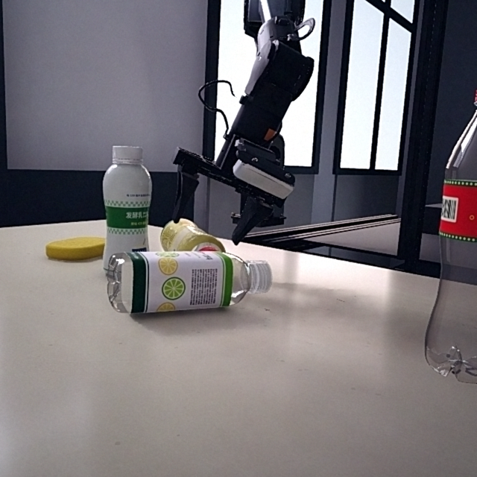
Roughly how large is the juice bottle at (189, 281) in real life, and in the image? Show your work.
Physical span ≈ 16.5 cm
Edge pixels: (108, 283), (259, 281)
Apparent span = √((259 - 108)² + (283 - 281)²) = 151 px
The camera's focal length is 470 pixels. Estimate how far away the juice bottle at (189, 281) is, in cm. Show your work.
Depth = focal length × physical span / apparent span = 470 × 16.5 / 151 = 51.4 cm
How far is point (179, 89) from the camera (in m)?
2.011
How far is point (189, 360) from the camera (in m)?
0.383
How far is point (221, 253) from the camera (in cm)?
52.9
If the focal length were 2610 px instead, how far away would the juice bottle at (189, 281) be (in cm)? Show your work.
Depth = focal length × physical span / apparent span = 2610 × 16.5 / 151 = 285.2 cm
